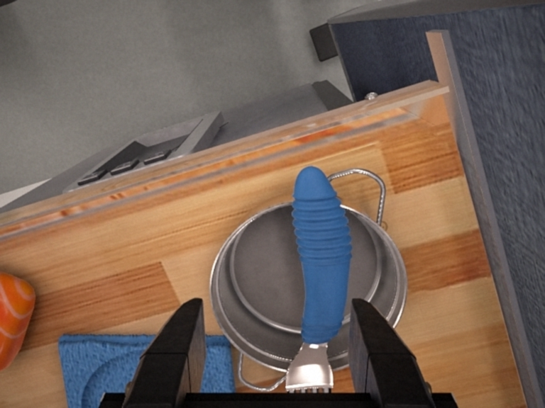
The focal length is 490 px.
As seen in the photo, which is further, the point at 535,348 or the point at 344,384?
the point at 344,384

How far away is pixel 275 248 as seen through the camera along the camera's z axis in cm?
27.5

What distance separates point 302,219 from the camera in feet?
0.72

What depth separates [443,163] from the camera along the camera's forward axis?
0.849 ft

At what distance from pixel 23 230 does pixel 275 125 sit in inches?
9.38

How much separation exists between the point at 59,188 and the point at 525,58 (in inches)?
18.17

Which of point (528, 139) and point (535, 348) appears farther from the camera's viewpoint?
point (535, 348)

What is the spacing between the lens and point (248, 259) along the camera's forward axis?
0.28 m

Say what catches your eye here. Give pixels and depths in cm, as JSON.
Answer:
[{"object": "fork", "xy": [318, 317], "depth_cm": 24.0}]

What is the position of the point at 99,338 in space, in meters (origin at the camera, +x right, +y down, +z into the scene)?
(-0.103, 0.080, 0.294)

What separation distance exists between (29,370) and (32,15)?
634 millimetres

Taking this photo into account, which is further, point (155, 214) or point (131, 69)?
point (131, 69)

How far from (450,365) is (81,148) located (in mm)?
702

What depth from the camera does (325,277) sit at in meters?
0.23

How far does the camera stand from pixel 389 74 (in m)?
0.39

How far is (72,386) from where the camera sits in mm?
301

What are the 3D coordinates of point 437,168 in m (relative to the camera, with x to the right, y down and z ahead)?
(0.087, -0.019, 0.259)

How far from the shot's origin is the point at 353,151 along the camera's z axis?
0.844 feet
